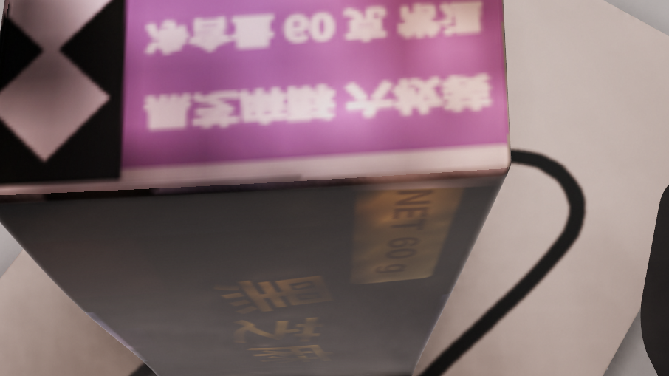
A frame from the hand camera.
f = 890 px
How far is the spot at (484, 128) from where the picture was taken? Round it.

3 in

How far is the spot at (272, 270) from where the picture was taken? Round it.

4 in

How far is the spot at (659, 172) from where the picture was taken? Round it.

7 in

